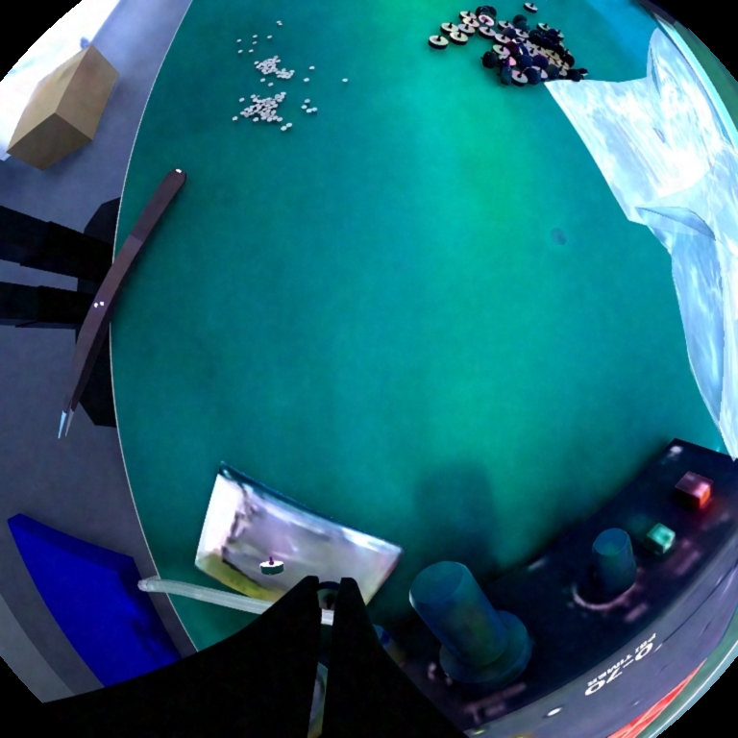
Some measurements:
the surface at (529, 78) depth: 8.6 centimeters
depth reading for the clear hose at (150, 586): 9.4 centimeters
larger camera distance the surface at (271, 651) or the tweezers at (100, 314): the tweezers at (100, 314)
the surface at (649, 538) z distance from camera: 6.7 centimeters
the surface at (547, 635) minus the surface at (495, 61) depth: -2.2 centimeters
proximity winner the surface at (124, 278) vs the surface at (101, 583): the surface at (124, 278)
